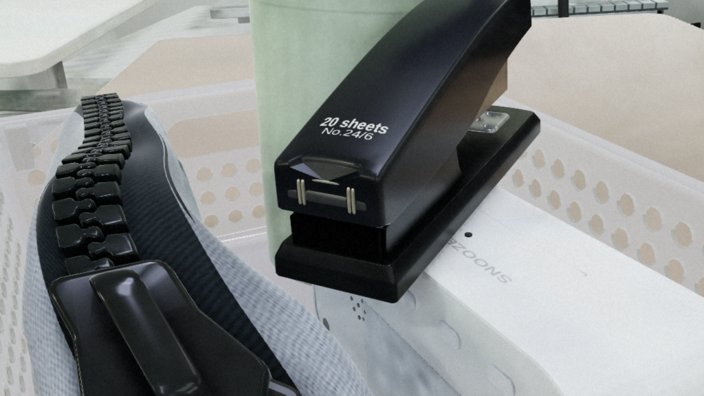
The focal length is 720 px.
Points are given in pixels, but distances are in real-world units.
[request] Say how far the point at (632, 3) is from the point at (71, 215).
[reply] ~1679 millimeters
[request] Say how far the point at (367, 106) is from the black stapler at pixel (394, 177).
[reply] ~23 millimeters
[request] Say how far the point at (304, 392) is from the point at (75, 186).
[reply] ~67 millimeters
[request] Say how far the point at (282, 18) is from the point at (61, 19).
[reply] ~973 millimeters
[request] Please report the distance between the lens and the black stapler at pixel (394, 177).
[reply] ~159 millimeters
